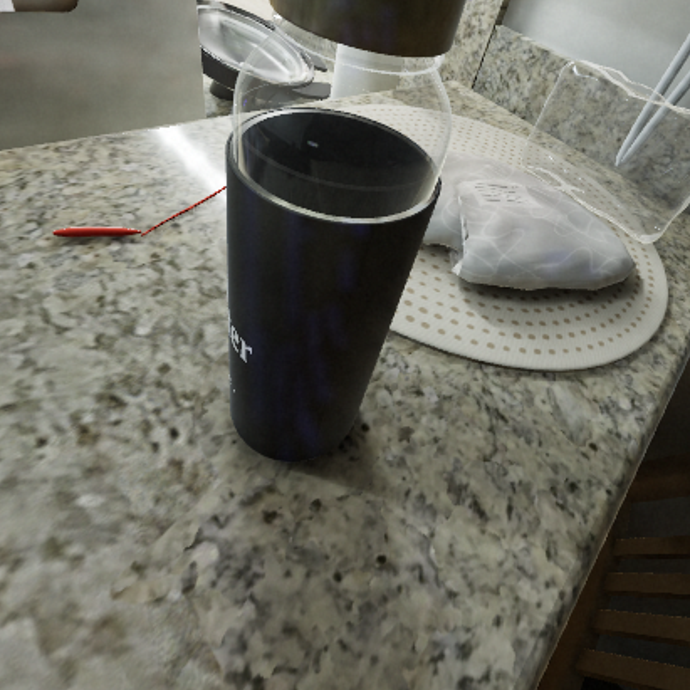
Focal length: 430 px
Input: What's the spatial distance between the clear shrink wrap @ <640, 136> and the dark bottle @ <334, 111>?
Output: Approx. 41.7 cm
Input: Tell me how far into the scene the dark bottle @ <334, 111> sits, measured from the camera.
Output: Approx. 9.4 cm
Input: Guess how far the clear shrink wrap @ <640, 136> is from the lens.
Output: Approx. 35.2 cm
Input: What distance separates the spot at <383, 371> from the camera?
Output: Approx. 28.8 cm
